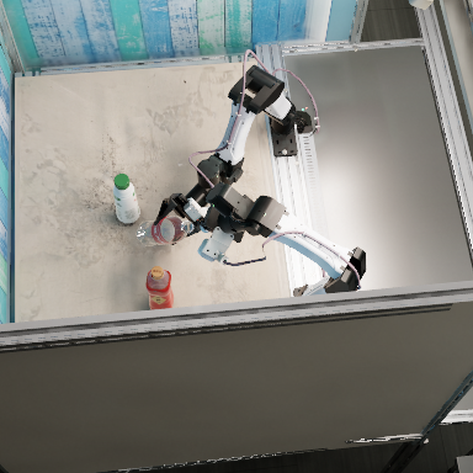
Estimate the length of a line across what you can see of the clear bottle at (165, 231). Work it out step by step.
Real span: about 6.6 cm
Edge pixels: (164, 218), (167, 243)
Span in the image = sqrt((167 - 164)^2 + (243 - 218)^2) = 25 px
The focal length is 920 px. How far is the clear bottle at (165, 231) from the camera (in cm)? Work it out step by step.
Distance from the camera = focal length * real span / span in the image = 920 * 6.6 / 25 = 242.9 cm
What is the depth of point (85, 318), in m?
1.425
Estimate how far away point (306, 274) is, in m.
2.511
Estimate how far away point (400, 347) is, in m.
1.653
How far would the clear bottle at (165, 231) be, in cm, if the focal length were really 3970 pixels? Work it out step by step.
Distance from the camera = focal length * real span / span in the image = 3970 * 6.6 / 25 = 1048.1 cm
